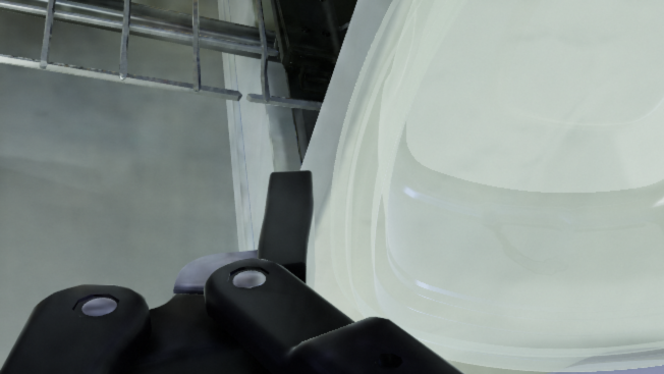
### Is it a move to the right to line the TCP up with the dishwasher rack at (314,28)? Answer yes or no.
no

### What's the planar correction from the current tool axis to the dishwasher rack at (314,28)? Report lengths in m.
left 0.053 meters / down 0.068 meters

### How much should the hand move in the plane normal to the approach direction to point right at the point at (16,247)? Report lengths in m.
left 0.236 meters / down 0.179 meters

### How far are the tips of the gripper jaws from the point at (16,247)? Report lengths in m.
~0.440 meters

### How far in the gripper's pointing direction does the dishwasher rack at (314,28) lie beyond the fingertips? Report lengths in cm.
~40.2 centimeters

